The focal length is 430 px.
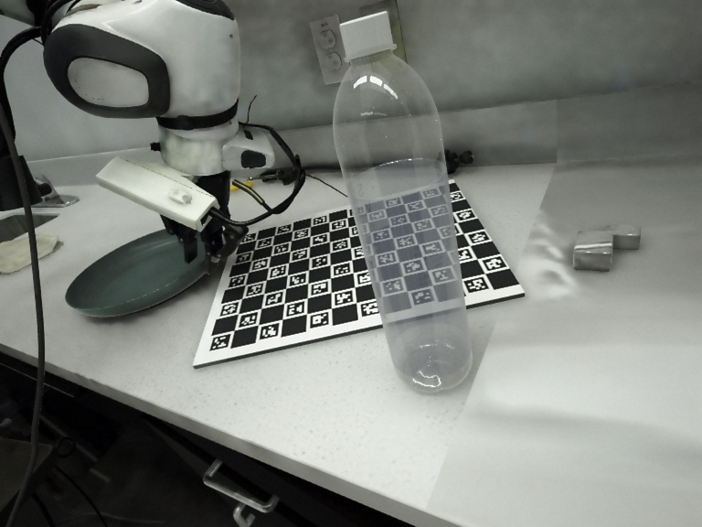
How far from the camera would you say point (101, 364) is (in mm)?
544

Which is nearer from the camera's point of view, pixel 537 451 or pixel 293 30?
pixel 537 451

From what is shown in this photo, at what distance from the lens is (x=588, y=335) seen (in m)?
0.391

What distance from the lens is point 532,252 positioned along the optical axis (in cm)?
52.0

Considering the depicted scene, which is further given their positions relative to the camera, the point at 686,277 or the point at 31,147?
the point at 31,147

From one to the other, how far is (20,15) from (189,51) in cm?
21.3

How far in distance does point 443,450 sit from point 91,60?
1.477 feet

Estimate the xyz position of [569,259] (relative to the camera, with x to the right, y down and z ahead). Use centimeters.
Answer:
(24.8, -0.5, 49.2)

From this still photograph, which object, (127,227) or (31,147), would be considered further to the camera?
(31,147)

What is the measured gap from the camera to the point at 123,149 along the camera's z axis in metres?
1.318

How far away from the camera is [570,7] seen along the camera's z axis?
2.017ft

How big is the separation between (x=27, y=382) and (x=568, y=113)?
195.2cm

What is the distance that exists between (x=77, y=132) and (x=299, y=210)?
1.015 m

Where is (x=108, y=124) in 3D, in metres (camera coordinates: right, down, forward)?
(-0.721, -0.412, 1.286)

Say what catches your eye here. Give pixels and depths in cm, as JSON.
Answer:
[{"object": "bottle", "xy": [398, 219], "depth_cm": 28.6}, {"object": "shiny grey block", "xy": [599, 251], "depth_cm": 45.1}, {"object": "faucet", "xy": [67, 198], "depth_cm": 133.8}]

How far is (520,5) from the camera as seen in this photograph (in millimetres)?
642

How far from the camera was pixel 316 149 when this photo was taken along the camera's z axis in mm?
951

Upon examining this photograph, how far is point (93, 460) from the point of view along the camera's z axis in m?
1.570
